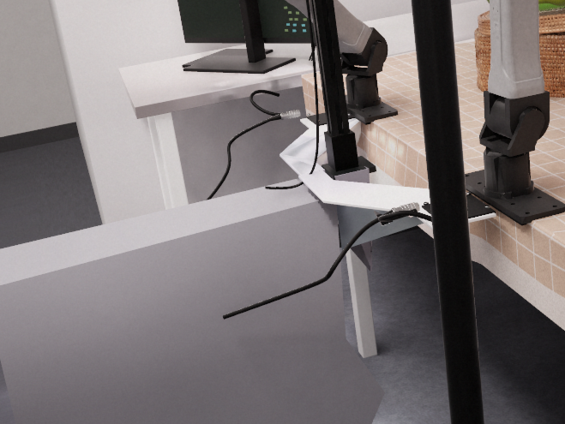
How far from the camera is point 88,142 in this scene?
2.820 m

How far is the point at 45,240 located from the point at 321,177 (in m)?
0.472

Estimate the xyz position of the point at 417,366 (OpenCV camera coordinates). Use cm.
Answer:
(34.0, 38.8, 237.5)

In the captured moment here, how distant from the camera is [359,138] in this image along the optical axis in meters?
1.893

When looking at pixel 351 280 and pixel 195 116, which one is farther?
pixel 195 116

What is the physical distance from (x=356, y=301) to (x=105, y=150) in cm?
94.6

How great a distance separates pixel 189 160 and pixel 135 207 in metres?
0.220

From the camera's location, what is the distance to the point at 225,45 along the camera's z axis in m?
2.836

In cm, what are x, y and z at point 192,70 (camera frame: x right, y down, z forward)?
(-24.4, -38.3, 255.3)

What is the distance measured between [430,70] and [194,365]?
41.65 inches

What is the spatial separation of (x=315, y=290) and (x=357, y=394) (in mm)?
196

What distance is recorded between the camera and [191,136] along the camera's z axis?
2.897 m

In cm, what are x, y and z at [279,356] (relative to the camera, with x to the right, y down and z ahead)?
(-0.4, 23.1, 150.5)

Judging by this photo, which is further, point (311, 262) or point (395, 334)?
point (395, 334)

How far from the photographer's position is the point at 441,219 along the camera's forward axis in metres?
0.517

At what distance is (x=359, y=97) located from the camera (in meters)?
1.845

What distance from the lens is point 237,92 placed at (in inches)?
91.06

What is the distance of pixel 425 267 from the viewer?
2901 millimetres

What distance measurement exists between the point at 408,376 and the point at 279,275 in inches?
36.92

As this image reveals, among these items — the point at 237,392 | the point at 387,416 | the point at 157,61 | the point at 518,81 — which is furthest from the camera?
the point at 157,61

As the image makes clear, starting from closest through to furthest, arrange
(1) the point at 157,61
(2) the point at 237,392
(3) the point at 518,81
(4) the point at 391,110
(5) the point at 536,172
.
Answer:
1. (3) the point at 518,81
2. (5) the point at 536,172
3. (2) the point at 237,392
4. (4) the point at 391,110
5. (1) the point at 157,61

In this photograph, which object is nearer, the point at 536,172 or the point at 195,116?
the point at 536,172

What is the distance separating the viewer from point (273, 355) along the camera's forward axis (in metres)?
1.503
